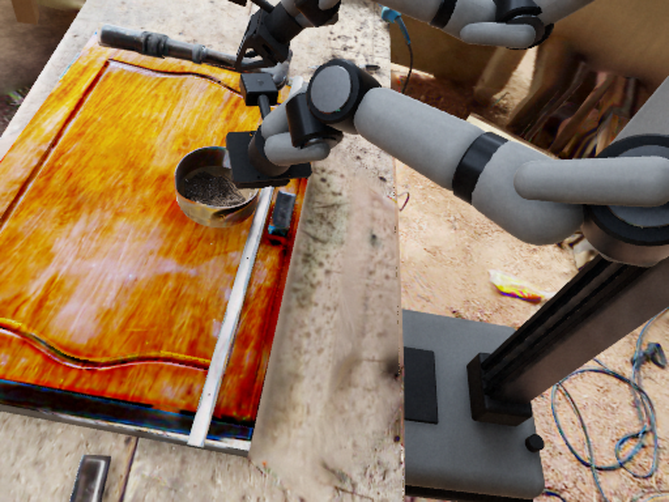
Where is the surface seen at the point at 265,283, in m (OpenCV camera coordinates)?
(-0.095, 0.044, 0.726)

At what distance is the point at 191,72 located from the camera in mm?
948

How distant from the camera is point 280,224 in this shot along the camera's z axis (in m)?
0.76

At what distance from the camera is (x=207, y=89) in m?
0.93

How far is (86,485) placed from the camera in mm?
550

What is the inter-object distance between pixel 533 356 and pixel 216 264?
730mm

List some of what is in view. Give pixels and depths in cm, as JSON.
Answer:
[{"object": "rusty nail can", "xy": [208, 213], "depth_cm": 69.2}, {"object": "grey metal strip", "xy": [241, 286], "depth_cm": 70.5}]

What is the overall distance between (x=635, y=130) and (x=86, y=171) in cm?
78.9

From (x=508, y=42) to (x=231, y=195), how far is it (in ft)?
1.57

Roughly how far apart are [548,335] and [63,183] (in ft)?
3.02

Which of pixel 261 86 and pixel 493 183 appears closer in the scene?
pixel 493 183

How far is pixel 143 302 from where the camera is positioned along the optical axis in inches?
26.40

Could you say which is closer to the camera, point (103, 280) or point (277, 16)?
point (103, 280)

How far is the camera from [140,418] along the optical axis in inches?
23.15

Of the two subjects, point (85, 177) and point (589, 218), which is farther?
point (85, 177)

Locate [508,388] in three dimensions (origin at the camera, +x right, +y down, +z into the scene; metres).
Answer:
(0.410, 0.324, 1.233)

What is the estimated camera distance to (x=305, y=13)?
79.7cm

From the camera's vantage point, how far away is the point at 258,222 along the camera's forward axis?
773mm
